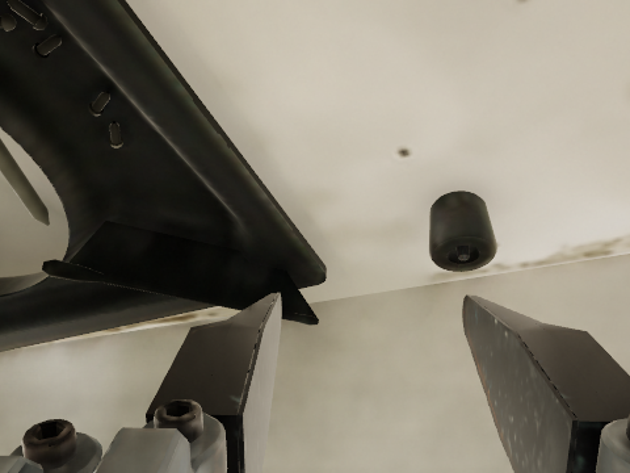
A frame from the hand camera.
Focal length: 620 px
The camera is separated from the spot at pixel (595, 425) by 7.4cm.
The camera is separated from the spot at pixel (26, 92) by 15.9cm.
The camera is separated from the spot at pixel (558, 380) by 8.3cm.
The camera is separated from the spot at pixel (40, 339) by 27.2cm.
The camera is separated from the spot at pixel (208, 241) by 22.2cm.
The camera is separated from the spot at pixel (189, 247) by 21.1cm.
